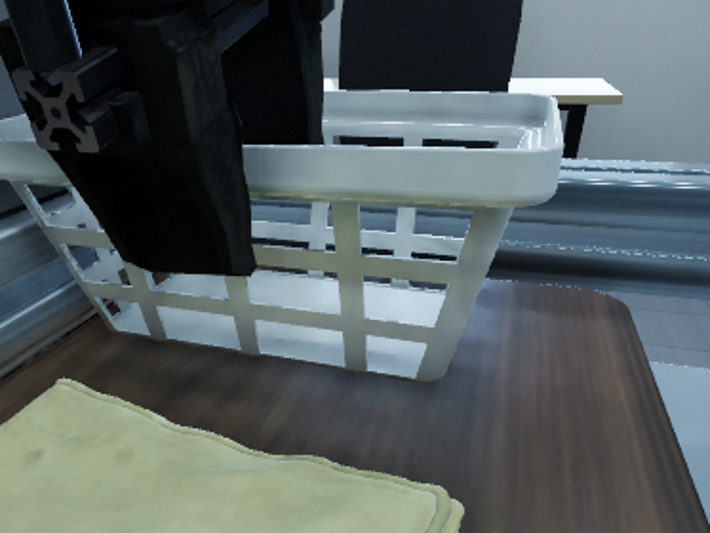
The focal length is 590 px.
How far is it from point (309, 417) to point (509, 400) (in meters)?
0.052

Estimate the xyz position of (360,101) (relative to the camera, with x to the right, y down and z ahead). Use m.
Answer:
(0.000, -0.056, 0.220)

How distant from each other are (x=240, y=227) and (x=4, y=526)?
70mm

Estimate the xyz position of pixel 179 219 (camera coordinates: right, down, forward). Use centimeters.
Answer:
(-3.4, -0.9, 11.3)

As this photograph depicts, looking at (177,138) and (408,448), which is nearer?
(177,138)

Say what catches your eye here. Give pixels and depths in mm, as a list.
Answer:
- white basket [408, 351]: 174 mm

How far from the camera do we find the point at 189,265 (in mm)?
120

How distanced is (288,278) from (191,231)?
0.366 ft

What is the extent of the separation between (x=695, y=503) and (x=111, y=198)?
128 millimetres

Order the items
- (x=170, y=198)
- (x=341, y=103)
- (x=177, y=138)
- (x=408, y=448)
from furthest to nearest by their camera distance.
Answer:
1. (x=341, y=103)
2. (x=408, y=448)
3. (x=170, y=198)
4. (x=177, y=138)

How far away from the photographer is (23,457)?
11.3cm

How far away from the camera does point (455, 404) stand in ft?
0.497

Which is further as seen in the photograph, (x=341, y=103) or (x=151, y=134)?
(x=341, y=103)

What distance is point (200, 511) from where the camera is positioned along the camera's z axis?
0.328 ft

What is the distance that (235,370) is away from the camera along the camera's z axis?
0.163m

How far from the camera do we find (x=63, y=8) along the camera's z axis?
7.6cm

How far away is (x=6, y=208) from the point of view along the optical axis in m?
0.167

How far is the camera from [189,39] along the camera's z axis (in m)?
0.087
